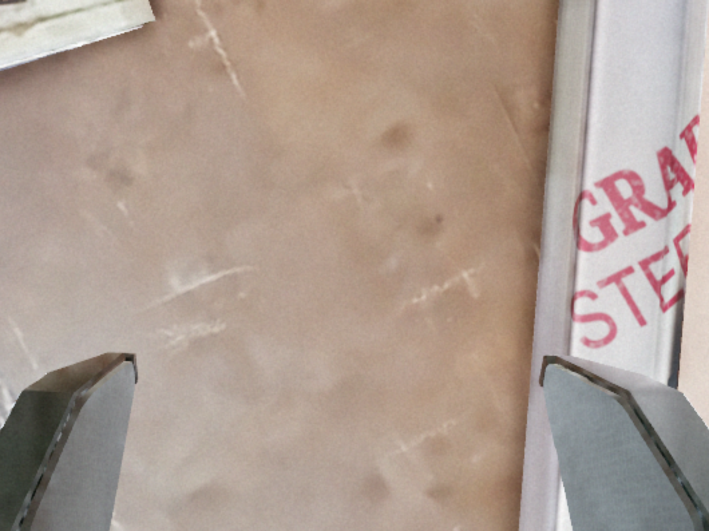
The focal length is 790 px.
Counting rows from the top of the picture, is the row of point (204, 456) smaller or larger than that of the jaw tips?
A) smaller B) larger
B)
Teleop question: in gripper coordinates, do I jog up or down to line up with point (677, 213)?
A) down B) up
A)
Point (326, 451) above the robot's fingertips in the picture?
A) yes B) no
B)
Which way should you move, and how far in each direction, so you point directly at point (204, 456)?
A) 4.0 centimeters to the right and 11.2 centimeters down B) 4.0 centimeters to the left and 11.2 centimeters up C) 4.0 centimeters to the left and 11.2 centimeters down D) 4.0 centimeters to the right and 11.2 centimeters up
C)
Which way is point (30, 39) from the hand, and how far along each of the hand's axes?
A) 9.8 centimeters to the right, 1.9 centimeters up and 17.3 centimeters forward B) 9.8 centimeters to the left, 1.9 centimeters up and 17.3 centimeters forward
B)
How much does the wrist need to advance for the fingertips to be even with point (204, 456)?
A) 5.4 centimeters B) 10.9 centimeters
B)
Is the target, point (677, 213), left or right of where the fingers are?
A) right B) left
A)
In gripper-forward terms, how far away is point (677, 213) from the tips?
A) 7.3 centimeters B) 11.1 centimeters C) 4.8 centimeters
B)
